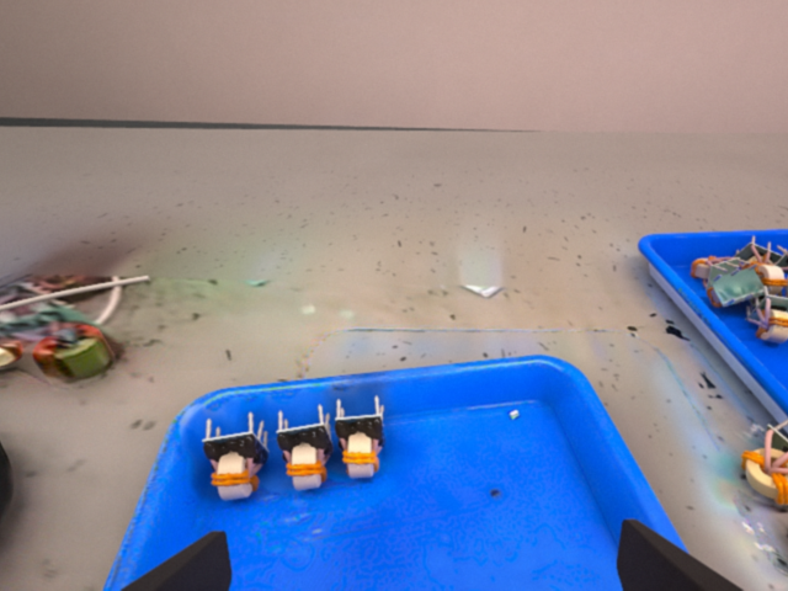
Question: side-to-side offset of the coil component near <357, 434> from fingertips
[A] left: 4.2 cm
[B] right: 4.2 cm
Answer: A

Question: The gripper needs to line up with the point at <745, 542>; what side-to-side move does that take?
[A] right: 16.5 cm
[B] left: 16.5 cm
Answer: A

Question: How far forward along the gripper's axis does the coil component near <357, 434> sit relative to the gripper's fingertips?
[A] 93.1 cm
[B] 26.0 cm
[C] 49.1 cm
[D] 13.7 cm
Answer: D

